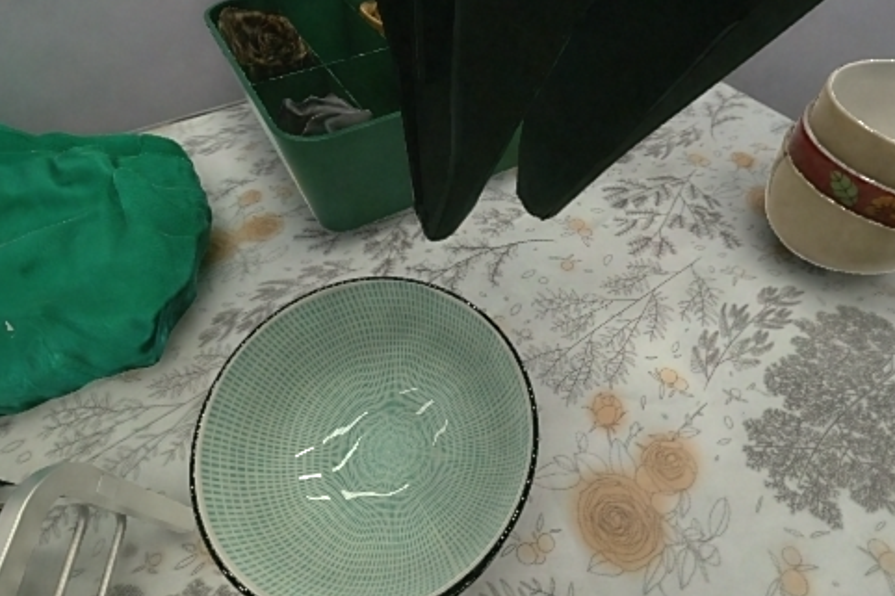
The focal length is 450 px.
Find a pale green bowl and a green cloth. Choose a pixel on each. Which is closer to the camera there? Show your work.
Pale green bowl: at (359, 457), depth ~ 18.9 cm
Green cloth: at (52, 249), depth ~ 25.8 cm
Compare the depths: 18.9 < 25.8
Answer: pale green bowl
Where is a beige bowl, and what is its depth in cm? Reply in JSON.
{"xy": [843, 234], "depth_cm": 26.5}
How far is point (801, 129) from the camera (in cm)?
27.5
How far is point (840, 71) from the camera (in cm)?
27.3
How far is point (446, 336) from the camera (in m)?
0.19
